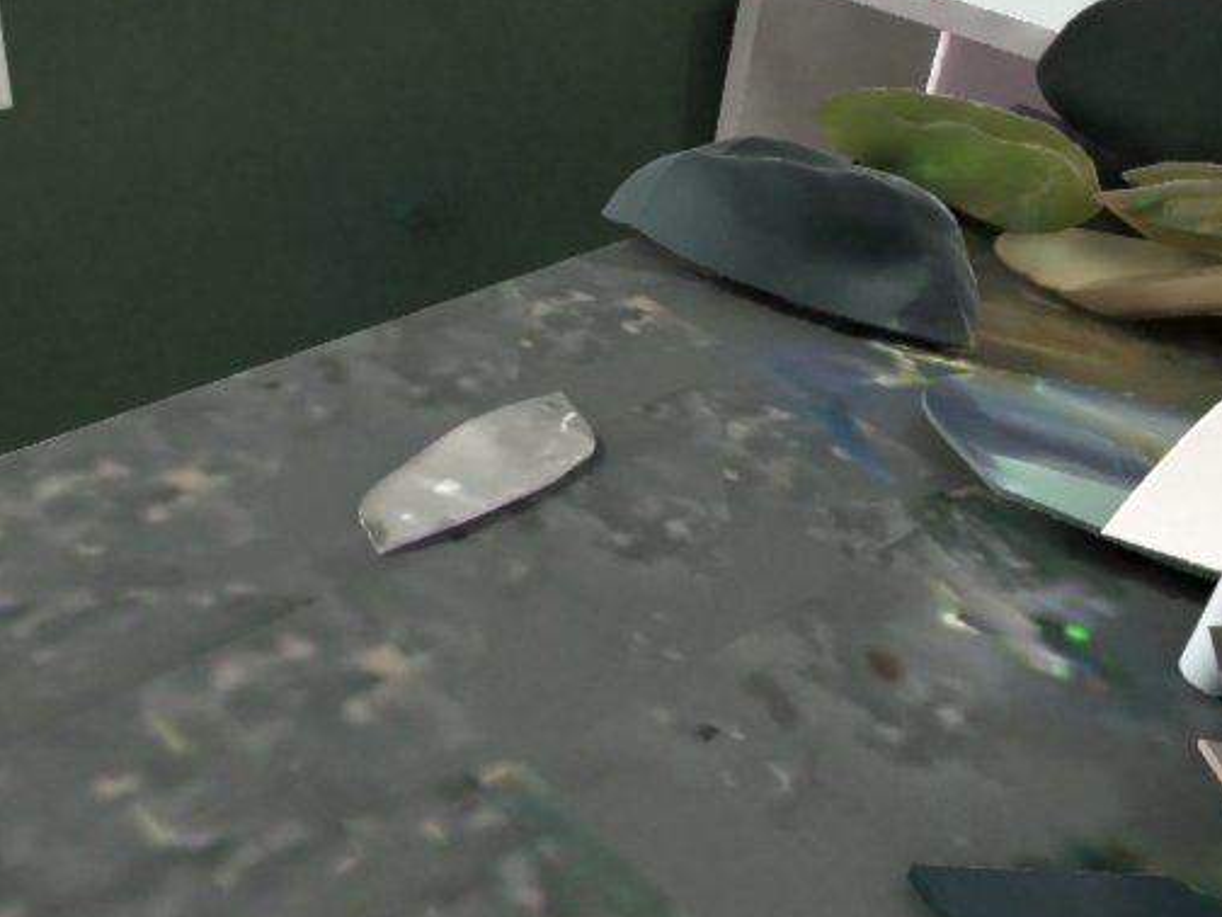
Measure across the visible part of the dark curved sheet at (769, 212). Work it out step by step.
True span ~ 12.9 cm
Endpoints: (642, 167), (976, 287)
Apparent span = sqrt((976 - 642)**2 + (287 - 167)**2) = 355 px
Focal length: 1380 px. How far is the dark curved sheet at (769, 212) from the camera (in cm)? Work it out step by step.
Depth = focal length * true span / apparent span = 1380 * 12.9 / 355 = 50.1 cm
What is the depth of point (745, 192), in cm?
49.7
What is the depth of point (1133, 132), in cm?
57.9
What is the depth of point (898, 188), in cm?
51.1
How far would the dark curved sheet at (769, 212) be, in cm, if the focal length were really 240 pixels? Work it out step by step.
Depth = focal length * true span / apparent span = 240 * 12.9 / 355 = 8.7 cm
